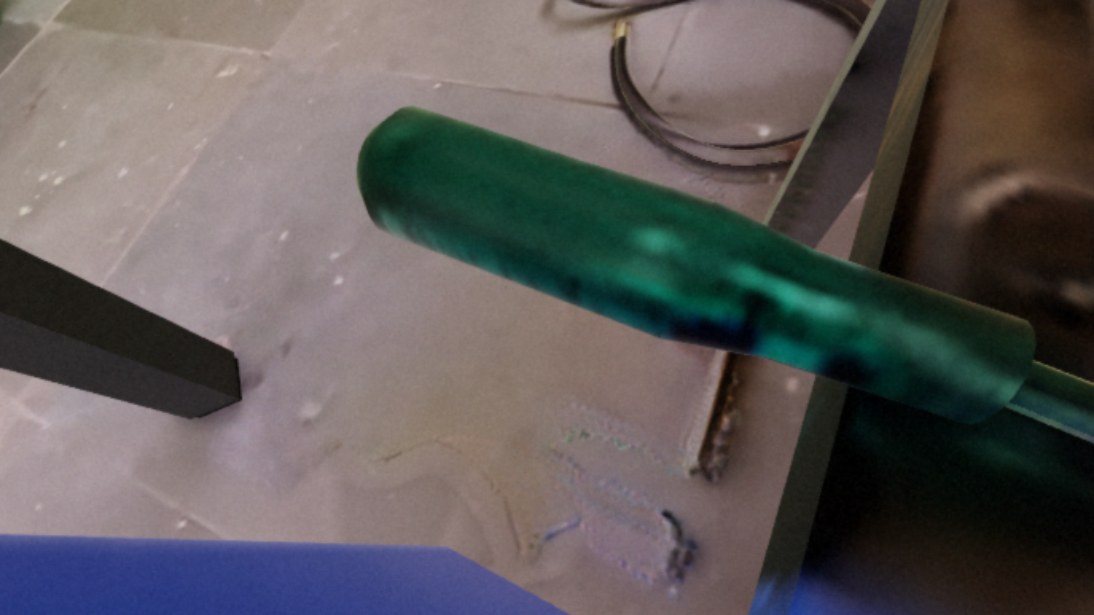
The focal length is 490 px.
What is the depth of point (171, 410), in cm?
47.8
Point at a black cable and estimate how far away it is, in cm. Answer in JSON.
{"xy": [718, 153], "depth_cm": 47.2}
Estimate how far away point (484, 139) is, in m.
0.088
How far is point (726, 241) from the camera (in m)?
0.074
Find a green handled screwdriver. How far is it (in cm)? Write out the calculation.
Location: (539, 198)
Opposite edges: (724, 350), (763, 224)
Size in pixels = √((763 - 724)² + (350 - 224)²) = 132 px
Real size ≈ 2.1 cm
Depth = focal length × real size / size in pixels = 490 × 2.1 / 132 = 7.8 cm
